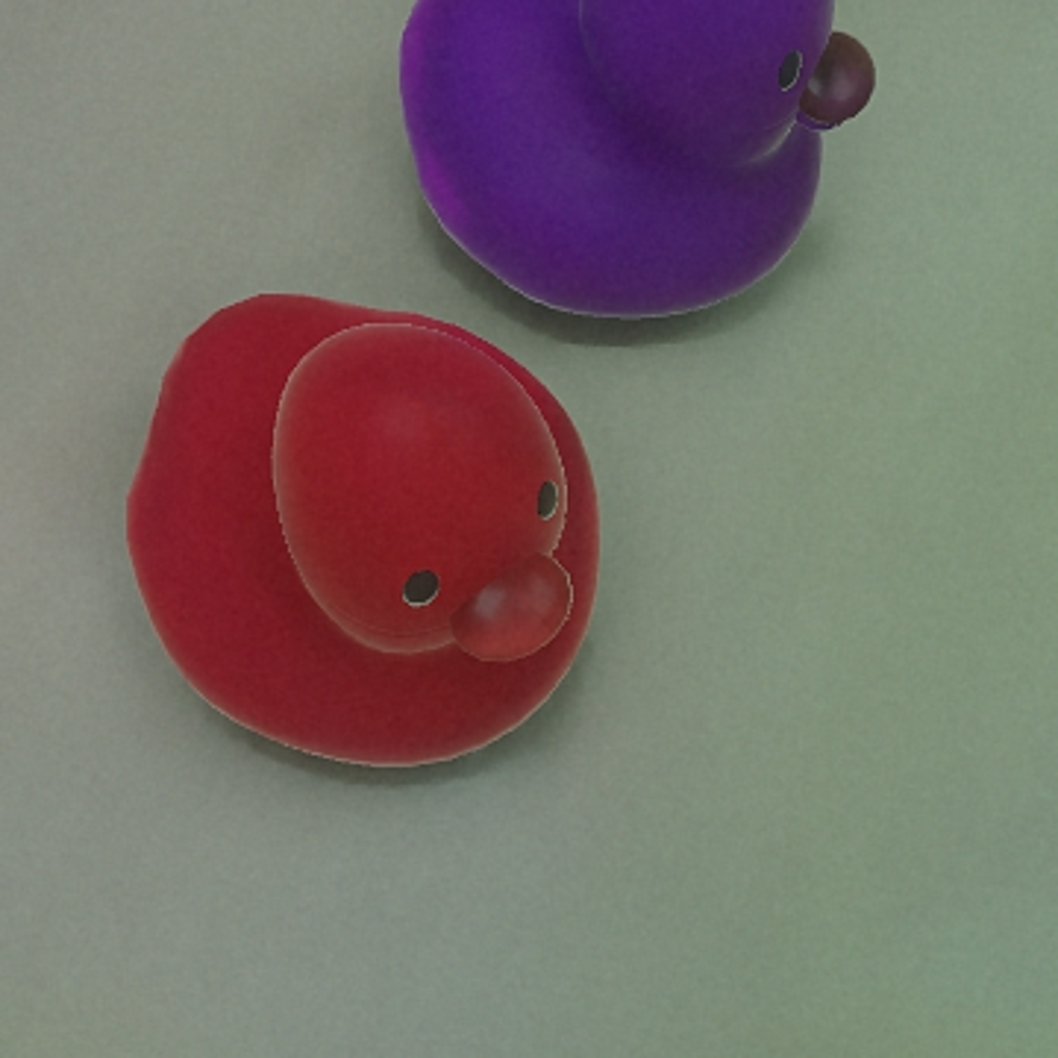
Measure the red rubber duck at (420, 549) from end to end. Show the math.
Real size ≈ 4.9 cm
Edges: (138, 465), (594, 602)
Size in the image = √((594 − 138)² + (602 − 465)²) = 476 px
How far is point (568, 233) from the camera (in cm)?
19.2
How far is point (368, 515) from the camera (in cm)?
14.3
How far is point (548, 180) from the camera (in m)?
0.192
